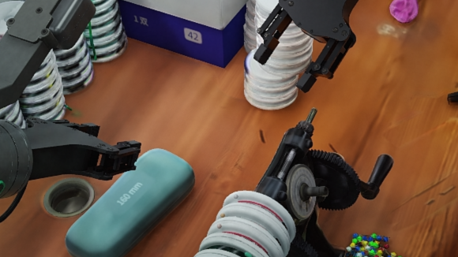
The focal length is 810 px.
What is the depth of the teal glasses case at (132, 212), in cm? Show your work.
Actual span ~ 6.5 cm
Edges: (109, 189), (151, 231)
Span in the image = sqrt((151 - 109)**2 + (231 - 189)**2) = 59 px
Depth = focal length * actual span / span in the image = 810 * 6.5 / 59 = 89.2 cm
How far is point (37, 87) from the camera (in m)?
0.951
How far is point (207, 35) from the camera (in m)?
1.052
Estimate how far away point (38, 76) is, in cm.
94.2
